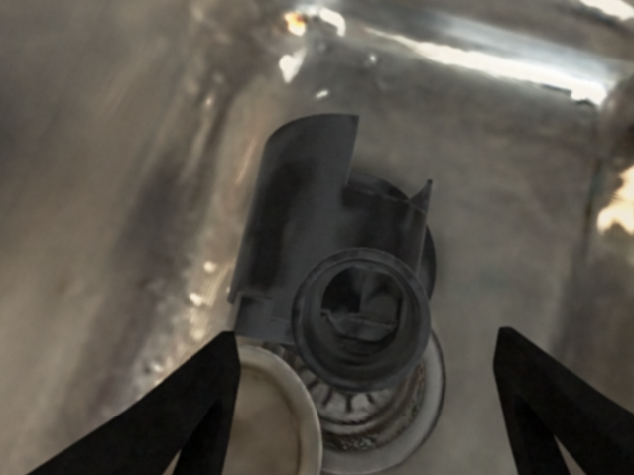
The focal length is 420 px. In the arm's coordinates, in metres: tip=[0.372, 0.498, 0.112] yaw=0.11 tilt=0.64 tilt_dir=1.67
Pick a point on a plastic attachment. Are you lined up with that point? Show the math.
Plastic attachment: pixel (354, 322)
Going straight down, the gripper lands at: (364, 326)
Gap right in the image ~ -0.004 m
Gap up in the image ~ 0.001 m
Image right, in the arm's axes = (cos(yaw), sin(yaw)) = (cos(0.11), sin(0.11)) = (0.994, 0.110)
Image up, in the arm's axes = (-sin(yaw), cos(yaw)) = (-0.110, 0.994)
Move = gap right * image right + gap up * image up = -0.004 * (0.994, 0.110) + 0.001 * (-0.110, 0.994) = (-0.004, 0.001) m
Target = tip + move = (0.372, 0.498) + (-0.004, 0.001) = (0.368, 0.499) m
Length of the move = sqrt((-0.004)**2 + 0.001**2) = 0.004 m
Lined up (within 0.02 m)? 0.004 < 0.02, so yes
